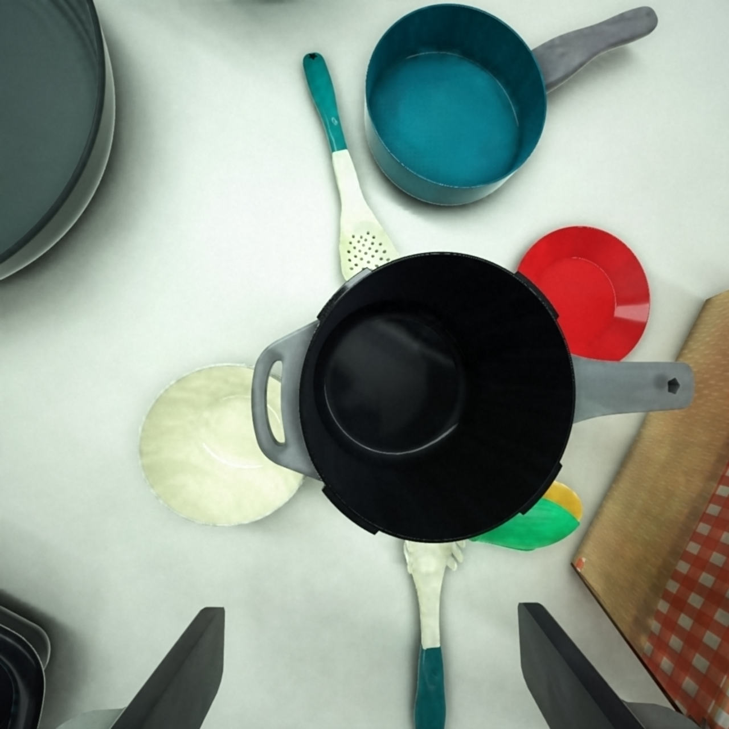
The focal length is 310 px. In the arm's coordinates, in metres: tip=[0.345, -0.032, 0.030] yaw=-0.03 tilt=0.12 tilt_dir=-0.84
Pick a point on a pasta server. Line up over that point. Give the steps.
Pasta server: at (430, 684)
Going straight down, the gripper lands at: (355, 489)
Error right in the picture ≈ 0.047 m
Error up in the picture ≈ -0.120 m
Picture right, in the arm's axes = (cos(yaw), sin(yaw)) = (cos(-0.03), sin(-0.03)) = (1.000, -0.030)
Picture up, in the arm's axes = (-sin(yaw), cos(yaw)) = (0.030, 1.000)
Move = error right × picture right + error up × picture up = 0.047 × (1.000, -0.030) + (-0.120) × (0.030, 1.000) = (0.043, -0.121) m
Target = tip + move = (0.345, -0.032) + (0.043, -0.121) = (0.388, -0.153) m
Distance to move = √(0.043² + (-0.121)²) = 0.128 m
Already lined up (within 0.02 m)? 0.128 ≥ 0.02, so no
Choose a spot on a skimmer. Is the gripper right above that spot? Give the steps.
Skimmer: at (357, 218)
Going straight down, the gripper lands at: (355, 489)
Error right in the picture ≈ 0.001 m
Error up in the picture ≈ 0.178 m
Picture right, in the arm's axes = (cos(yaw), sin(yaw)) = (cos(-0.03), sin(-0.03)) = (1.000, -0.030)
Picture up, in the arm's axes = (-sin(yaw), cos(yaw)) = (0.030, 1.000)
Move = error right × picture right + error up × picture up = 0.001 × (1.000, -0.030) + 0.178 × (0.030, 1.000) = (0.006, 0.178) m
Target = tip + move = (0.345, -0.032) + (0.006, 0.178) = (0.351, 0.146) m
Distance to move = √(0.006² + 0.178²) = 0.178 m
Lined up (within 0.02 m)? 0.178 ≥ 0.02, so no
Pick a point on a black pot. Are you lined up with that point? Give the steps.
Black pot: at (443, 396)
Going straight down, the gripper lands at: (355, 489)
Error right in the picture ≈ 0.058 m
Error up in the picture ≈ 0.062 m
Picture right, in the arm's axes = (cos(yaw), sin(yaw)) = (cos(-0.03), sin(-0.03)) = (1.000, -0.030)
Picture up, in the arm's axes = (-sin(yaw), cos(yaw)) = (0.030, 1.000)
Move = error right × picture right + error up × picture up = 0.058 × (1.000, -0.030) + 0.062 × (0.030, 1.000) = (0.060, 0.060) m
Target = tip + move = (0.345, -0.032) + (0.060, 0.060) = (0.405, 0.028) m
Distance to move = √(0.060² + 0.060²) = 0.085 m
Lined up (within 0.02 m)? 0.085 ≥ 0.02, so no
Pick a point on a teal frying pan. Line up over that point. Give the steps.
Teal frying pan: at (482, 116)
Going straight down, the gripper lands at: (355, 489)
Error right in the picture ≈ 0.087 m
Error up in the picture ≈ 0.255 m
Picture right, in the arm's axes = (cos(yaw), sin(yaw)) = (cos(-0.03), sin(-0.03)) = (1.000, -0.030)
Picture up, in the arm's axes = (-sin(yaw), cos(yaw)) = (0.030, 1.000)
Move = error right × picture right + error up × picture up = 0.087 × (1.000, -0.030) + 0.255 × (0.030, 1.000) = (0.095, 0.252) m
Target = tip + move = (0.345, -0.032) + (0.095, 0.252) = (0.440, 0.220) m
Distance to move = √(0.095² + 0.252²) = 0.269 m
Already lined up (within 0.02 m)? 0.269 ≥ 0.02, so no
